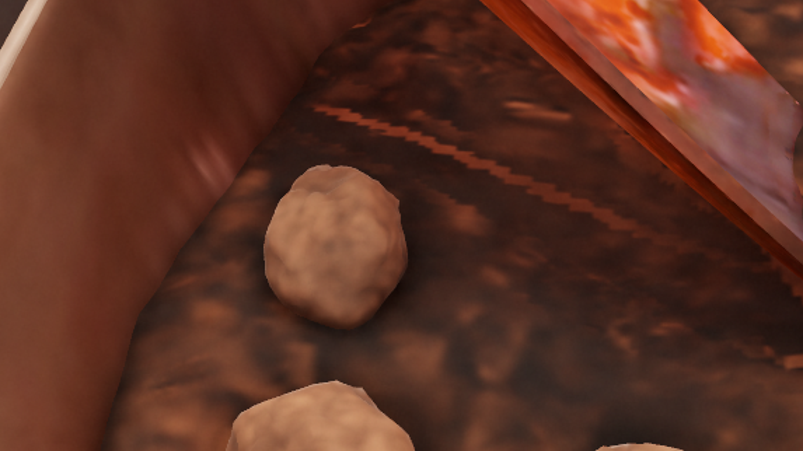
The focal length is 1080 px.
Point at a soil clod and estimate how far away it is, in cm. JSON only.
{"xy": [311, 236], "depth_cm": 14.2}
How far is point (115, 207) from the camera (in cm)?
14.3
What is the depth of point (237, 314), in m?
0.144
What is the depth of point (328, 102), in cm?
19.4
